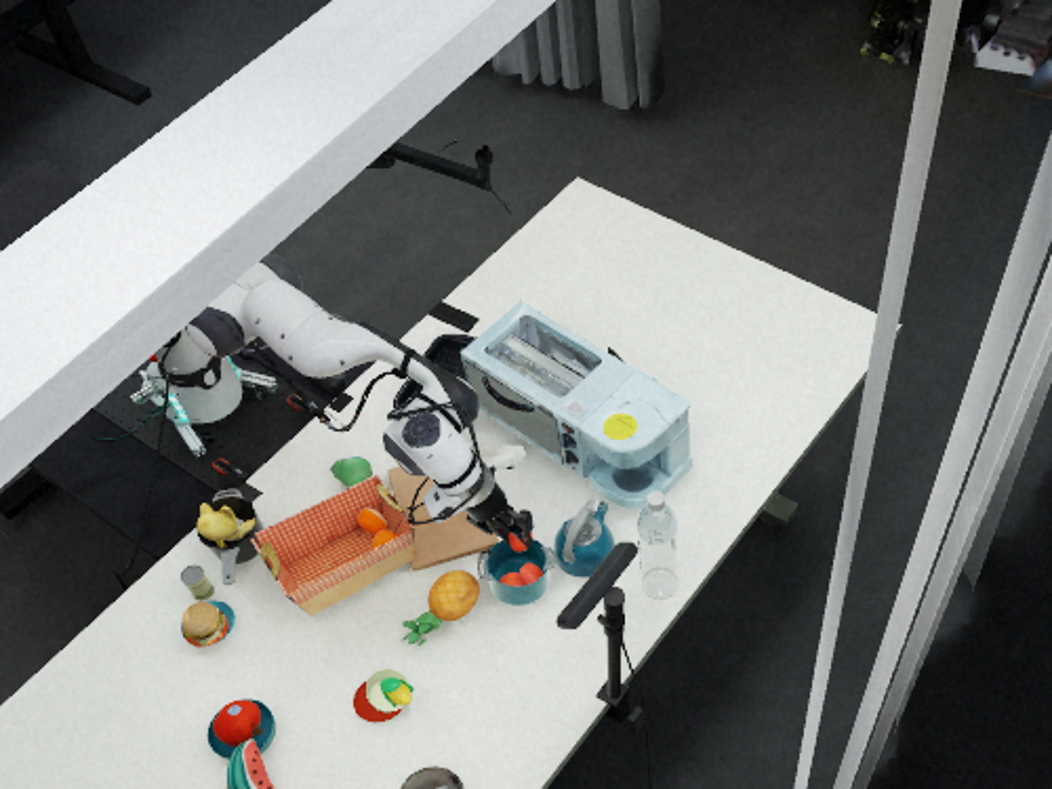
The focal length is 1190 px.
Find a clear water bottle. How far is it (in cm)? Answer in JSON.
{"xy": [659, 524], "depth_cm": 207.4}
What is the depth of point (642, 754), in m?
2.911
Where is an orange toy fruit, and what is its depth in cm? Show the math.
Pixel: (457, 588)
Edges: (408, 640), (473, 575)
Size in pixels = sqrt((473 - 408)**2 + (640 - 575)**2) = 92 px
Physical size ~ 16.8 cm
Depth = focal length * physical size / size in pixels = 1190 * 16.8 / 92 = 217.3 cm
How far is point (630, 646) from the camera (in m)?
2.220
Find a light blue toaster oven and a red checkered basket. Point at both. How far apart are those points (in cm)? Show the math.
Light blue toaster oven: pixel (644, 423), depth ~ 225.4 cm
Red checkered basket: pixel (327, 550), depth ~ 232.9 cm
Offset across the image ~ 67.1 cm
Depth offset = 232.9 - 225.4 = 7.5 cm
Total distance = sqrt(offset across the image**2 + depth offset**2) = sqrt(67.1**2 + 7.5**2) = 67.5 cm
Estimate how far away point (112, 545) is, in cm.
326.5
